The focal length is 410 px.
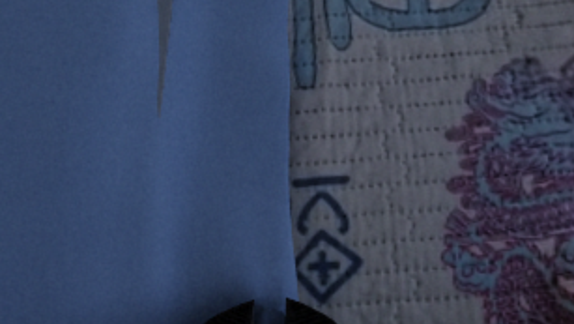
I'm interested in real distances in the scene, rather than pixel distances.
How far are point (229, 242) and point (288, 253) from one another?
2.4 centimetres

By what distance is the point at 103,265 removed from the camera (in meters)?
0.16

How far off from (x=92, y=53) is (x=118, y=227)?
0.07 metres

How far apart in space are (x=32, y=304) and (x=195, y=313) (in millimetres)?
60

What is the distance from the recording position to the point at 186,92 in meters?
0.18

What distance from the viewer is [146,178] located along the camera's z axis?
168 mm

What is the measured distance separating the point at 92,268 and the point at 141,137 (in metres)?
0.05

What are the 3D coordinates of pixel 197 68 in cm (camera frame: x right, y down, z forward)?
(-4.3, -4.4, 18.6)

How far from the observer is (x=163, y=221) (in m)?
0.17

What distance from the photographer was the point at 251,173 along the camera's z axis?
178 mm

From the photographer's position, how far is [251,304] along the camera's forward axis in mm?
145

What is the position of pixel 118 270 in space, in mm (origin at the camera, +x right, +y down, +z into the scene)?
(-66, 41, 159)

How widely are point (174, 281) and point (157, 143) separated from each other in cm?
5.6

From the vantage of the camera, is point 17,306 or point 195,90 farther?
point 195,90

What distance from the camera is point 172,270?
16.5 centimetres

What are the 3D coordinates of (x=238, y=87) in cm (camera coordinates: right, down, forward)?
(-2.4, -3.5, 18.7)

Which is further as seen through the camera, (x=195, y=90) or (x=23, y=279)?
(x=195, y=90)

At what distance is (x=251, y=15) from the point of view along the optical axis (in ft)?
0.64

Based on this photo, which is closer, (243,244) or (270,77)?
(243,244)

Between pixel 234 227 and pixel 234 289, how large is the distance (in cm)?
2.4

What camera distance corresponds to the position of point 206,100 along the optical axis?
185 millimetres
